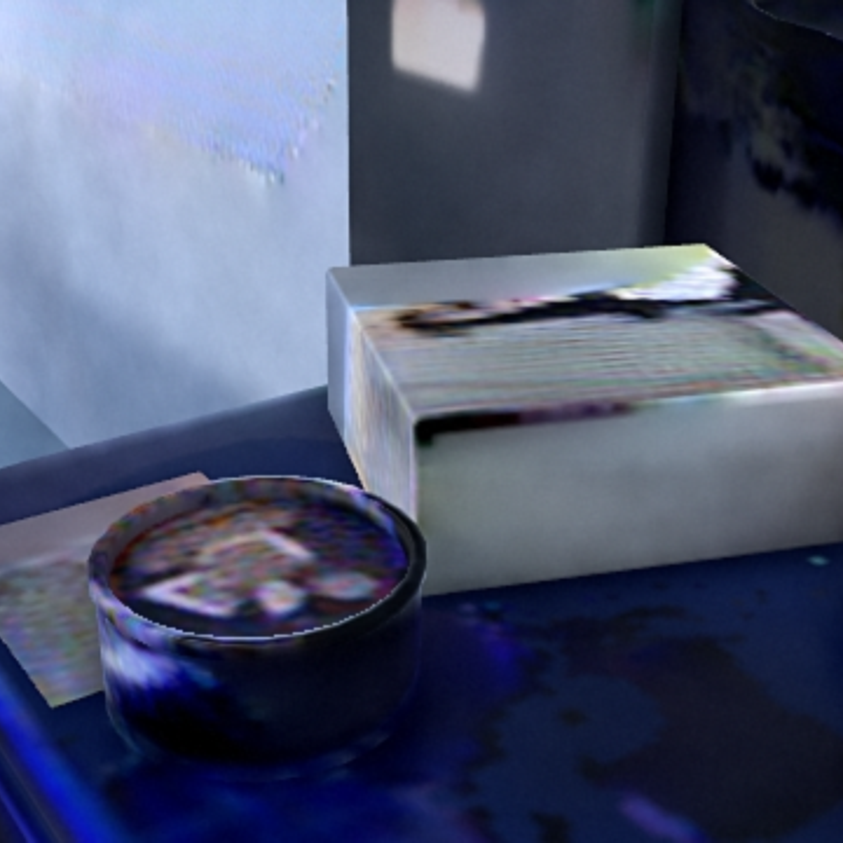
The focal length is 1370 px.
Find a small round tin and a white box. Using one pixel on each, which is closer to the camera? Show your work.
Small round tin: pixel (211, 581), depth: about 27.4 cm
White box: pixel (528, 450), depth: about 31.4 cm
Depths: 27.4 < 31.4
Closer: small round tin
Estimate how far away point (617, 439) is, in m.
0.319
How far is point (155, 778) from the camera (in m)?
0.263
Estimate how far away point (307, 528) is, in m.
0.295
